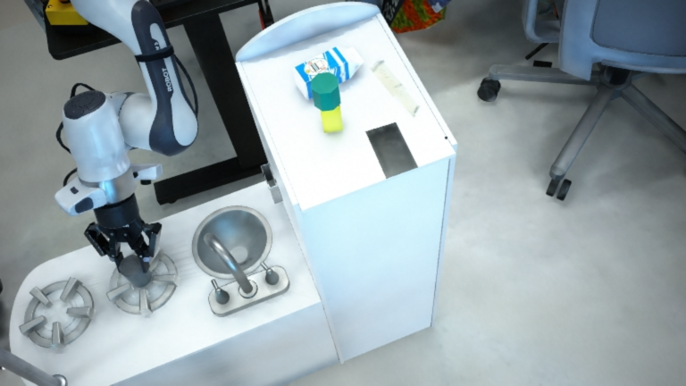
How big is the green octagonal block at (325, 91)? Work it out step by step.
Real span ≈ 5.3 cm
Opposite edges: (322, 72), (328, 110)
Apparent span = sqrt((328 - 322)^2 + (110 - 72)^2) = 38 px
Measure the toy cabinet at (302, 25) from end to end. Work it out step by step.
Real span ≈ 21.1 cm
Opposite edges: (244, 46), (367, 3)
Apparent span = sqrt((367 - 244)^2 + (46 - 3)^2) = 130 px
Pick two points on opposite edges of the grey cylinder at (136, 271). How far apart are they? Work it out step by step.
Real span ≈ 7.0 cm
Opposite edges: (123, 258), (148, 283)
Apparent span = sqrt((148 - 123)^2 + (283 - 258)^2) = 35 px
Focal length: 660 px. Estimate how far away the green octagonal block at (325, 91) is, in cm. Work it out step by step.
Distance from the camera = focal length * real span / apparent span = 660 * 5.3 / 38 = 92.1 cm
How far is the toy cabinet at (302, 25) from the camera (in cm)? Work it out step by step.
Distance from the camera = focal length * real span / apparent span = 660 * 21.1 / 130 = 107.1 cm
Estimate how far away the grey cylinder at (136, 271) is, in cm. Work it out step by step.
Distance from the camera = focal length * real span / apparent span = 660 * 7.0 / 35 = 132.0 cm
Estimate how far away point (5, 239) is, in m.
1.893
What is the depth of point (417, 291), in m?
1.423
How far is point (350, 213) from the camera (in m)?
1.016
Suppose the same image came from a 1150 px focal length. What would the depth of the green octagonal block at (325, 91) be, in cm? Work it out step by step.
Distance from the camera = focal length * real span / apparent span = 1150 * 5.3 / 38 = 160.4 cm
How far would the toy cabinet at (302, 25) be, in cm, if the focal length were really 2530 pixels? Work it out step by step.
Distance from the camera = focal length * real span / apparent span = 2530 * 21.1 / 130 = 410.6 cm
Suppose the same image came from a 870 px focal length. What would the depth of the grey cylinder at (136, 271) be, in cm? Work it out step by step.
Distance from the camera = focal length * real span / apparent span = 870 * 7.0 / 35 = 174.0 cm
